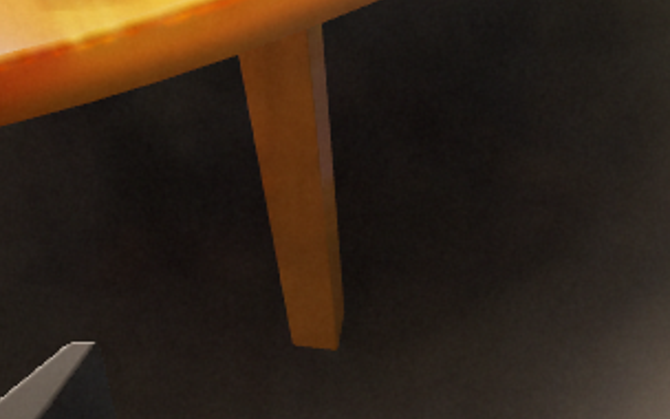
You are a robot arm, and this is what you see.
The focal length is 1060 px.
Question: What depth does the camera see pixel <274, 80> at? Tell me briefly.
Answer: Estimated at 65.7 centimetres.

Question: Say the depth of pixel <309, 162>. Tell me briefly.
Answer: Maybe 73.1 centimetres.

Question: Quick one: pixel <267, 195> nearer the lens than pixel <331, 287>? Answer yes or no.
Answer: Yes.

Question: How far does pixel <329, 287> lie from the point of view of this shot? Tell me briefly.
Answer: Depth: 89.6 centimetres.

